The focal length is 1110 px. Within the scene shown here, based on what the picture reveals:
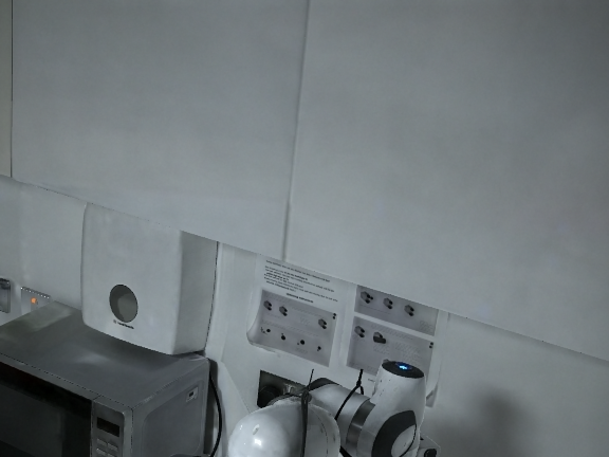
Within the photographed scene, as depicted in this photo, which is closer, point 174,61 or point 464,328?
point 174,61

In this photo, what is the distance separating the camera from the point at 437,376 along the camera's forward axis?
2.123m

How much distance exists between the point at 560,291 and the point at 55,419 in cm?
107.1

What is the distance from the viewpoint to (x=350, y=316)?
217.9 cm

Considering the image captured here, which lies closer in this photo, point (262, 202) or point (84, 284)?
point (262, 202)

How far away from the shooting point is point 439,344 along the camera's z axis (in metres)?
2.102

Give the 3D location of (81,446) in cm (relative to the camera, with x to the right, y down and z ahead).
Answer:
(-43.8, 43.0, 217.8)

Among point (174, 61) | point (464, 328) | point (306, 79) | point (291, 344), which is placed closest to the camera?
point (306, 79)

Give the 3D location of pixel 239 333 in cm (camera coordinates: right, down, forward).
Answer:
(-13.6, 22.0, 232.0)

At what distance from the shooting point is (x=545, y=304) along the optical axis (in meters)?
1.664

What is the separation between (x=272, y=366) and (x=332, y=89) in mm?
769

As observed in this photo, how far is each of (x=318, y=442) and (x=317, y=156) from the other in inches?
20.52

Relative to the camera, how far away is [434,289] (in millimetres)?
1746

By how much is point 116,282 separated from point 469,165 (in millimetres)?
895

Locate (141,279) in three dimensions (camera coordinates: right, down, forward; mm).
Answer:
(-329, 103, 2230)

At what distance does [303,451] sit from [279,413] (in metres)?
0.065

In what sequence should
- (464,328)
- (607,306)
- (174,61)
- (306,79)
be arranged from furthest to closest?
(464,328), (174,61), (306,79), (607,306)

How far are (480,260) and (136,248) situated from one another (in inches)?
31.26

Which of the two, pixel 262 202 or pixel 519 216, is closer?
pixel 519 216

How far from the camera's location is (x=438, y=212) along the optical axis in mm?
1706

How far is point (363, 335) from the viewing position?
85.71 inches

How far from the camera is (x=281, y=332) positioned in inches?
89.28

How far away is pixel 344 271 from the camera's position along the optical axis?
1815 millimetres
